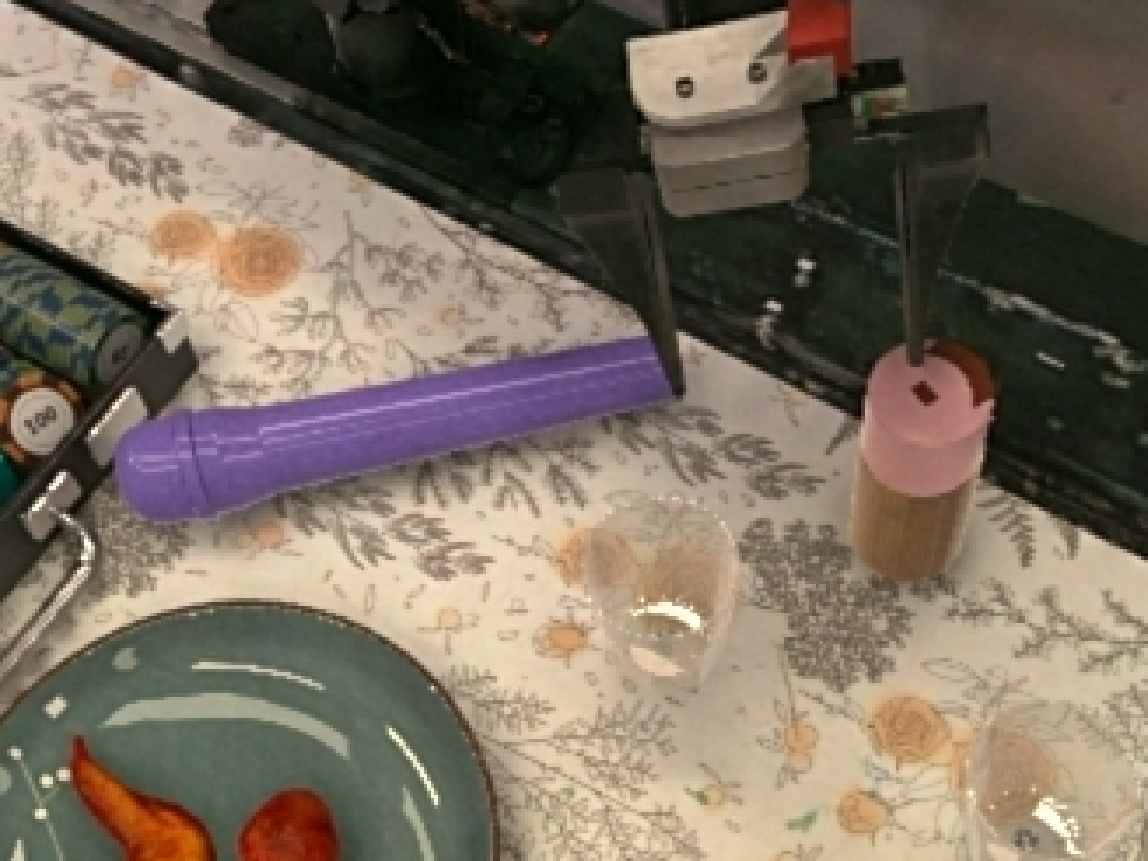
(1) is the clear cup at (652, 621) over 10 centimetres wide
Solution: no
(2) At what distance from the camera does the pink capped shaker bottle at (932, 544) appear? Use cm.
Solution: Looks like 72.5 centimetres.
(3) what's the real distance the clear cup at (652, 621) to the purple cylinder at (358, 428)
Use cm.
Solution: Approximately 14.6 centimetres.
